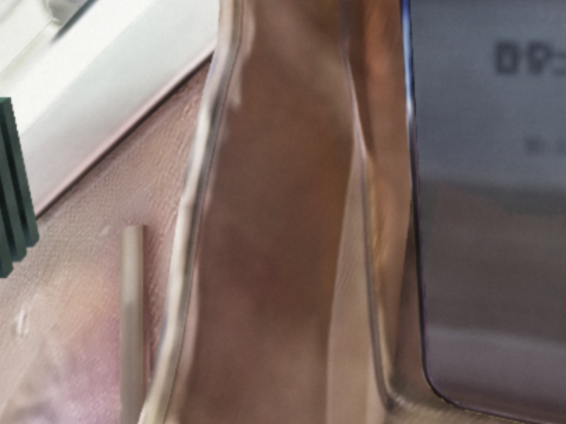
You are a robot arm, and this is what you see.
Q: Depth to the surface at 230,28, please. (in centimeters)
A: 14.0 centimeters
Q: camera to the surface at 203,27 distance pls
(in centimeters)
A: 26.4 centimeters
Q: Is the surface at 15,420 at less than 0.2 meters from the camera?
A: no
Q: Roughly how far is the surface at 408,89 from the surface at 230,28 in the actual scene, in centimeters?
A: 4.0 centimeters
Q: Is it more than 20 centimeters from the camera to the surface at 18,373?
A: yes
